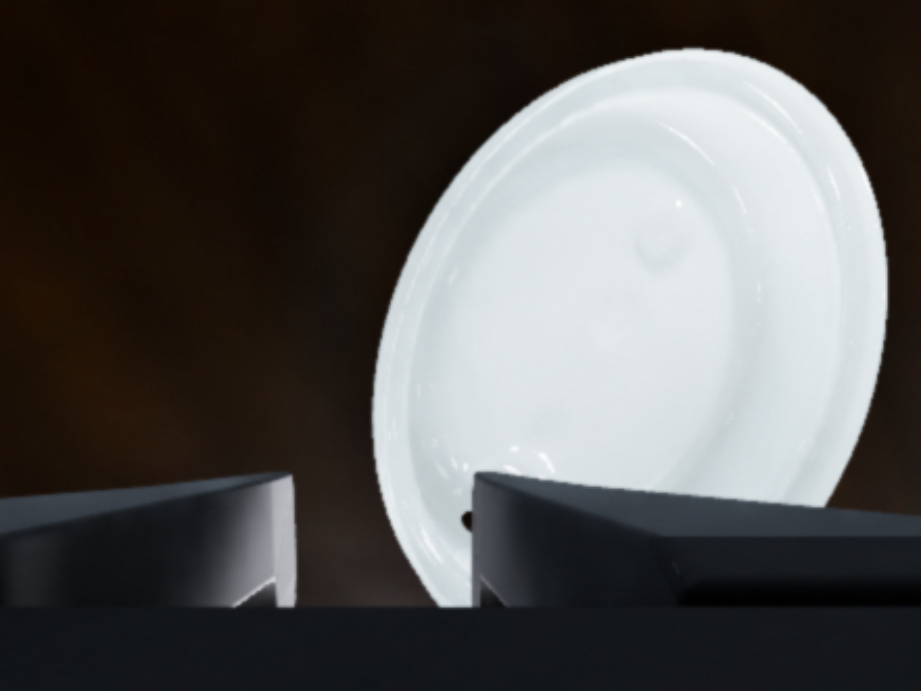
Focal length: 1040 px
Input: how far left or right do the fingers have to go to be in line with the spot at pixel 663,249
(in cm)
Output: 4.3 cm right
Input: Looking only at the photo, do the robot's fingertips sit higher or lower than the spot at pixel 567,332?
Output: lower
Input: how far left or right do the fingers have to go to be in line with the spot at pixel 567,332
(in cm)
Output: 2.7 cm right
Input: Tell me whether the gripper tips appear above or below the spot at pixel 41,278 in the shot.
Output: below
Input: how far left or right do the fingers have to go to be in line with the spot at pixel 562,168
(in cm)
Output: 2.5 cm right
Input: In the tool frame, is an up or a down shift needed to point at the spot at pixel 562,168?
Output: up
